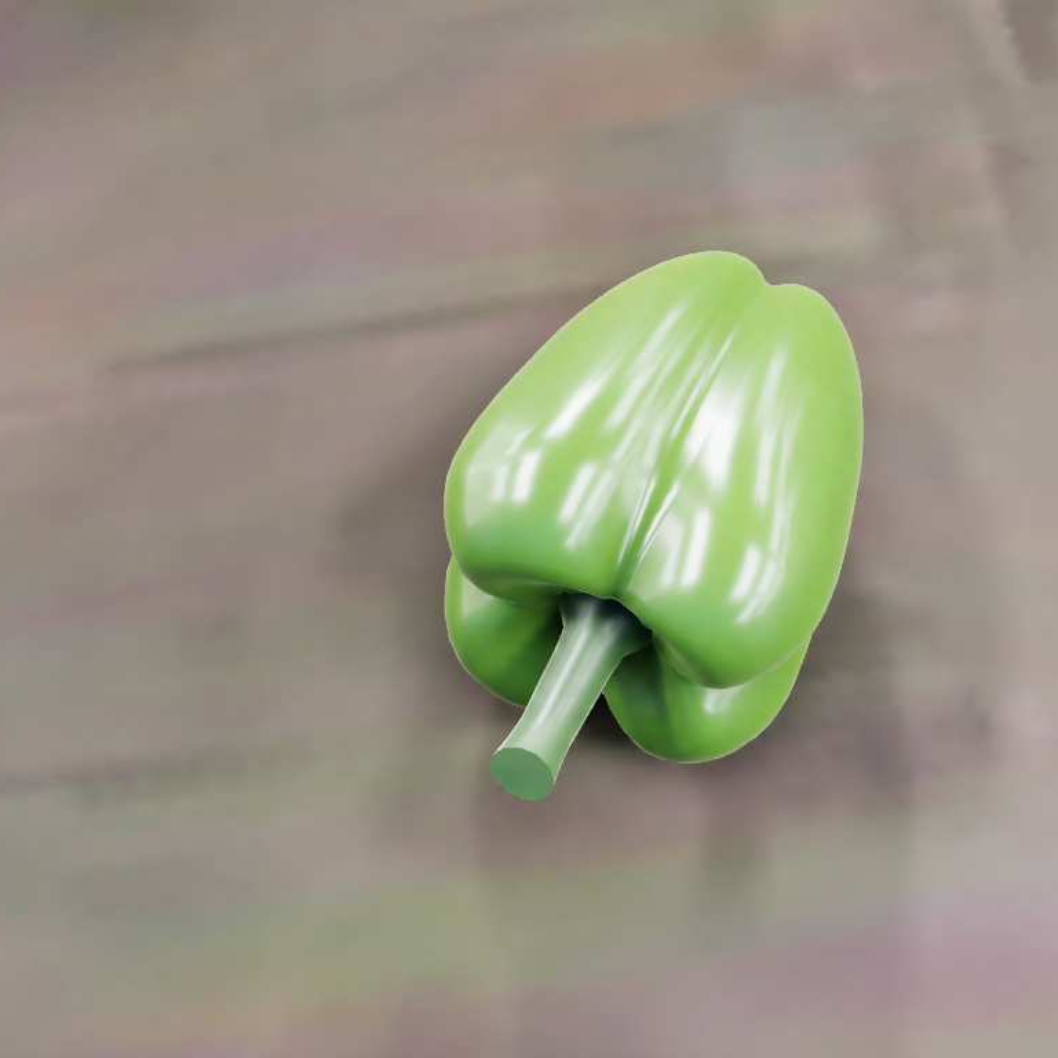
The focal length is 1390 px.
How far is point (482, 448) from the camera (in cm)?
13.9
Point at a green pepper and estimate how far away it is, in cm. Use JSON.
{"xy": [712, 480], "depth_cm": 13.8}
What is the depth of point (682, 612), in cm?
13.4
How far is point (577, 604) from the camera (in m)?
0.147
